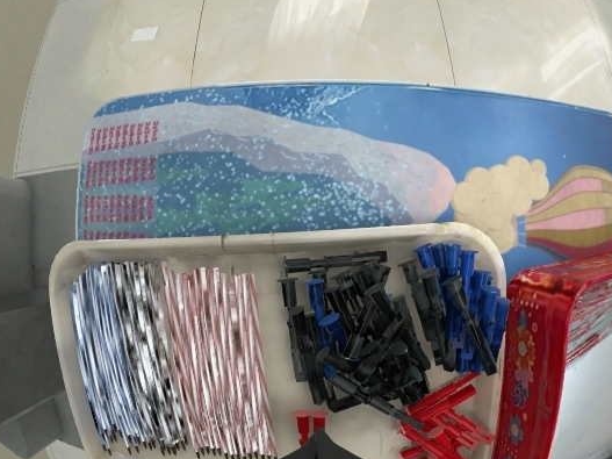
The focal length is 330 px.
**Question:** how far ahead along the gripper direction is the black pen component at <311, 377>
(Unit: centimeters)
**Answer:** 1.0 cm.

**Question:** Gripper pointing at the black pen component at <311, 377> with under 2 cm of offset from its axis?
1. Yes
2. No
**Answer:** 2

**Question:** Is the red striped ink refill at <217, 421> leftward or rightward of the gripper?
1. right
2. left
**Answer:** 2

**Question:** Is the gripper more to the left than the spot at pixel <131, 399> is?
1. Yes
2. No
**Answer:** 2

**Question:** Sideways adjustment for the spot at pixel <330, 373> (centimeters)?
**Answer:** 0.6 cm right.

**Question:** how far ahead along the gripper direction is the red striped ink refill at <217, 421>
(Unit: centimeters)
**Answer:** 1.6 cm.

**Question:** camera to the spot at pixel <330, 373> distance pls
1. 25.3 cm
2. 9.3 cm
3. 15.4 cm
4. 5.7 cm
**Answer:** 3

